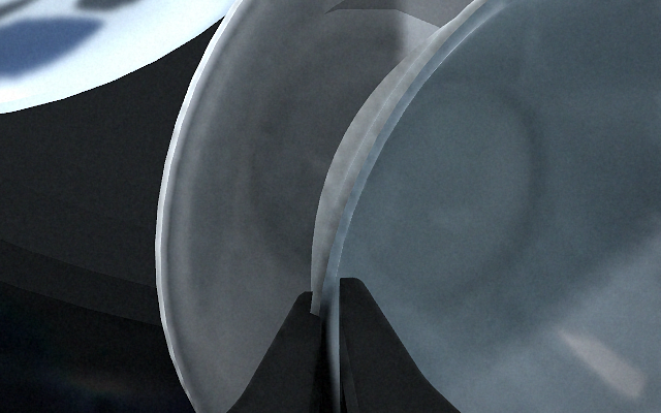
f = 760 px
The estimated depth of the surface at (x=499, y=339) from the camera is 17.2 cm.
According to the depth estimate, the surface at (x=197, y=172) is 13.8 cm from the camera.
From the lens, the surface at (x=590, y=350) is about 16.9 cm away.
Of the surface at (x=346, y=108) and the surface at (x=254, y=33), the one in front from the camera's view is the surface at (x=254, y=33).
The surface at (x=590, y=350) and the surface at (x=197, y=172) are 9.6 cm apart.
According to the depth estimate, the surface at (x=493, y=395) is 16.4 cm from the camera.
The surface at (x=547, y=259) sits 17.7 cm from the camera.
